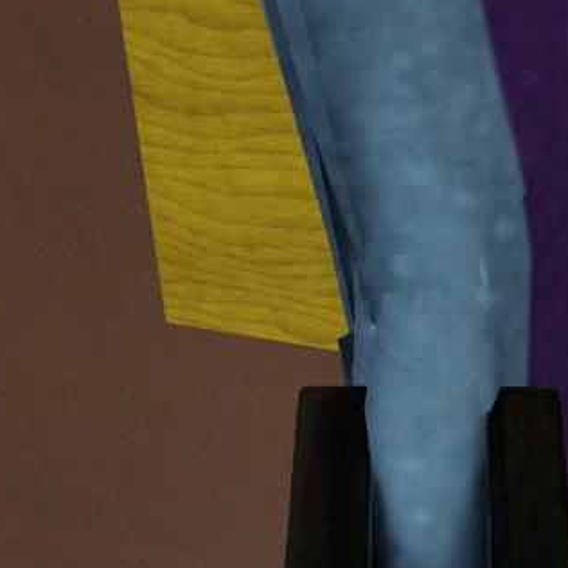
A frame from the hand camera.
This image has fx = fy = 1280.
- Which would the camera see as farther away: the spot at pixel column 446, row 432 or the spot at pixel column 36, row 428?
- the spot at pixel column 36, row 428
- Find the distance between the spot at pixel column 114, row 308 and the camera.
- 0.446m
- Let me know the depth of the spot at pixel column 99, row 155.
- 0.413m
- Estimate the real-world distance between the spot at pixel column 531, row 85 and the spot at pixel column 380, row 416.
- 0.042m
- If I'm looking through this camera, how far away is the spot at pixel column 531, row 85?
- 0.132m
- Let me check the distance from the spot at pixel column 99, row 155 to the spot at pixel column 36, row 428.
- 0.129m
